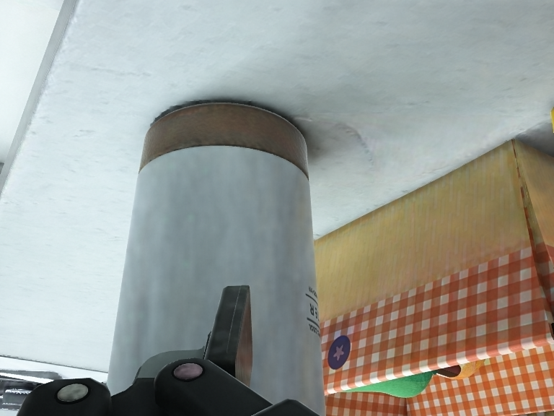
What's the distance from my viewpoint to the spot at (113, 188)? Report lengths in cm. Its depth is about 34.5 centimetres.
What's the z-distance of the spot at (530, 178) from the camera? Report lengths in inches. Looks like 11.3 inches.
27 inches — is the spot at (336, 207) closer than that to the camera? yes
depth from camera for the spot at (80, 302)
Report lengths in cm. About 53.9 centimetres.
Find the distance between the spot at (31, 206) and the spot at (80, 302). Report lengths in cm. ~19.2 centimetres
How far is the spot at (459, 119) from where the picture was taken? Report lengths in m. I'd say 0.284 metres.
